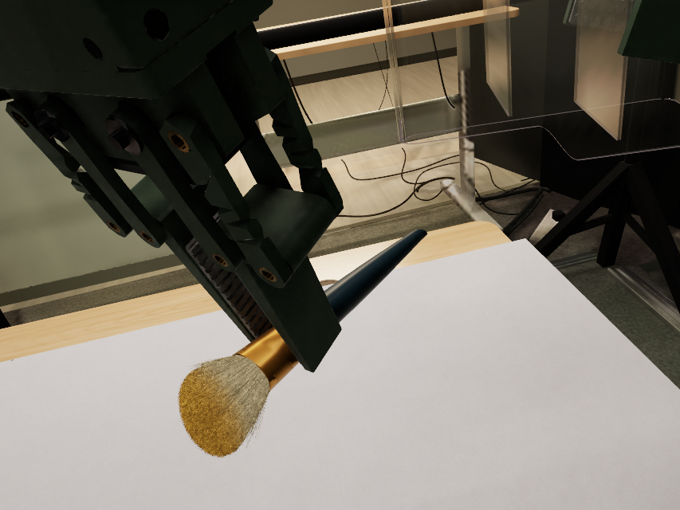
Estimate depth: the spot at <292, 92>.
[A] 8.0 cm
[B] 13.2 cm

[B] 13.2 cm

Estimate depth: the spot at <479, 425>.
[A] 71.8 cm
[B] 130.3 cm
[C] 39.6 cm

[C] 39.6 cm

Estimate depth: the spot at <665, 263>.
[A] 313.0 cm
[B] 485.2 cm
[C] 201.9 cm
[D] 130.2 cm

[D] 130.2 cm

Estimate depth: the spot at <616, 209>.
[A] 143.5 cm
[B] 232.1 cm
[C] 88.8 cm

[A] 143.5 cm

